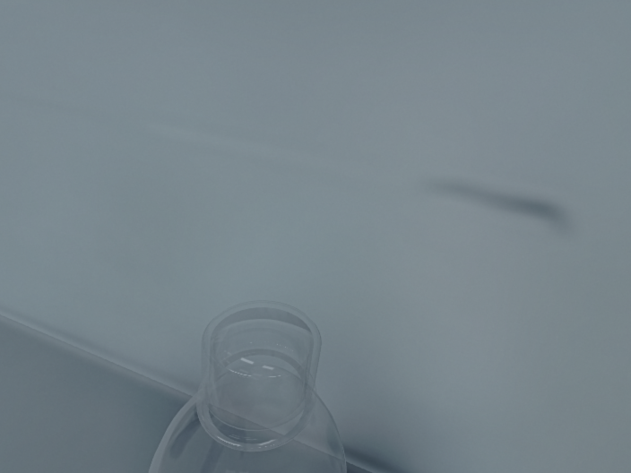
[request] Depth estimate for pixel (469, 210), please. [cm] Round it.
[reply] 18 cm
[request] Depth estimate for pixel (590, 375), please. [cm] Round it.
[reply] 19 cm
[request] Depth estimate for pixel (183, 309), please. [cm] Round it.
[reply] 29 cm
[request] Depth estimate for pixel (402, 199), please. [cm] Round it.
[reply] 20 cm
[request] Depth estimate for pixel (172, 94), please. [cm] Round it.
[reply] 22 cm
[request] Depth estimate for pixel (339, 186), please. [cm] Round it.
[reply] 21 cm
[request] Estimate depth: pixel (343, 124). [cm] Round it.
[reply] 19 cm
